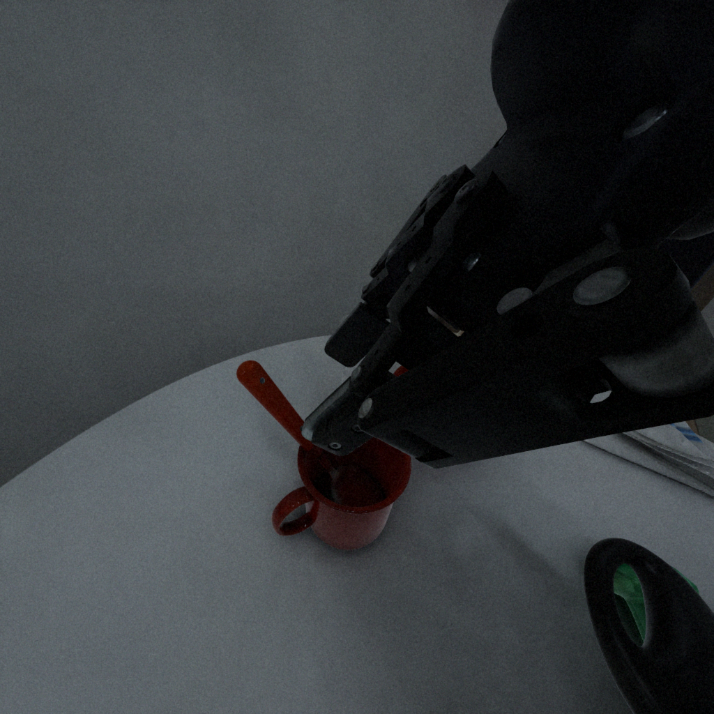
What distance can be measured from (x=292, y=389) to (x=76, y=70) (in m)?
0.457

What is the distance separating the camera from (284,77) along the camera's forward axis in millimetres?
420

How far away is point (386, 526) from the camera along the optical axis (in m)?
0.242

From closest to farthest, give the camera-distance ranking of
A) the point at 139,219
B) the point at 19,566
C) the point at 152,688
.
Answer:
1. the point at 152,688
2. the point at 19,566
3. the point at 139,219

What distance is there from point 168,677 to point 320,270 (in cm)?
63.4

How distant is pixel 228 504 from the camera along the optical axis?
24.3 cm

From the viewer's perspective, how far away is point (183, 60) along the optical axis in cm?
35.0

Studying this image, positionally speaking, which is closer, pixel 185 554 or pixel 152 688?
pixel 152 688

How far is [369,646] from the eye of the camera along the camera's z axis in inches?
7.03

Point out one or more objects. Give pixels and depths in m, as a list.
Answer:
- black pot (649, 671): 0.106 m
- spoon (348, 489): 0.245 m

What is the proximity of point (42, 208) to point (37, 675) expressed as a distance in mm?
482

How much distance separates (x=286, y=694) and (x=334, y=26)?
31.33 inches

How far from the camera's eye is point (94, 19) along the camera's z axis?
29.6 centimetres

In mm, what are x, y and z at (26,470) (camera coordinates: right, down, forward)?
(-318, 109, 249)

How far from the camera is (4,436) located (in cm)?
43.5

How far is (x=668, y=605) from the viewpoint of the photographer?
12.8cm

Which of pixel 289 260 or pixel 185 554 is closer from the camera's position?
pixel 185 554

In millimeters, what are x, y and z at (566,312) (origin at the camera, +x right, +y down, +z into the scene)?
(28, -6, 34)
